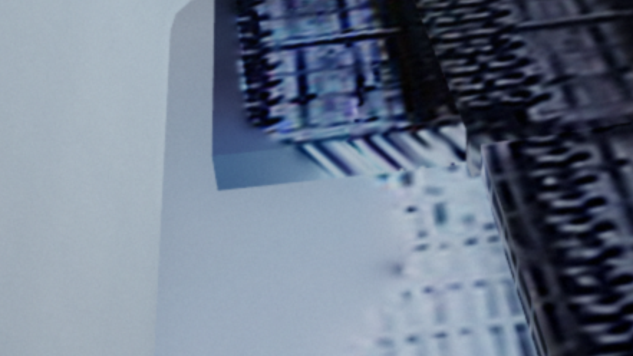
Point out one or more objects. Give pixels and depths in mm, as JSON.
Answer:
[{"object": "black rectangular module", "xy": [312, 29], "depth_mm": 470}]

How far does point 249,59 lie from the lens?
1.500 feet

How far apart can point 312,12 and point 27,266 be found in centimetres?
21.0

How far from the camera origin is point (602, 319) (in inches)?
13.30

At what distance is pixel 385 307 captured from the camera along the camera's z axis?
1.213 ft

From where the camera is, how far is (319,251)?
0.392 meters

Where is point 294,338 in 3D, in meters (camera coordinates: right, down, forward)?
(-0.006, 0.046, 0.363)

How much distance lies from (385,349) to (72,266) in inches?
3.60

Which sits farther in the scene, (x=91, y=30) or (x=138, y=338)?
(x=91, y=30)

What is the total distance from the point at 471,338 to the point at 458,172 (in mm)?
77

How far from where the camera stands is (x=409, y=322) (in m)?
0.364

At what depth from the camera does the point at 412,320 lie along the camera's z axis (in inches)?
14.35

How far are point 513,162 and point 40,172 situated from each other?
15.0 centimetres

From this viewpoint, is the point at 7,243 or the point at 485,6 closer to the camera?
the point at 7,243

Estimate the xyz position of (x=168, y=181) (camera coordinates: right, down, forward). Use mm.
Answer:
(-50, 1, 428)

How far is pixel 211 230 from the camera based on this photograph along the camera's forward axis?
0.405 metres

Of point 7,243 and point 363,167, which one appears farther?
point 363,167

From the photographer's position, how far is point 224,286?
38.4 cm
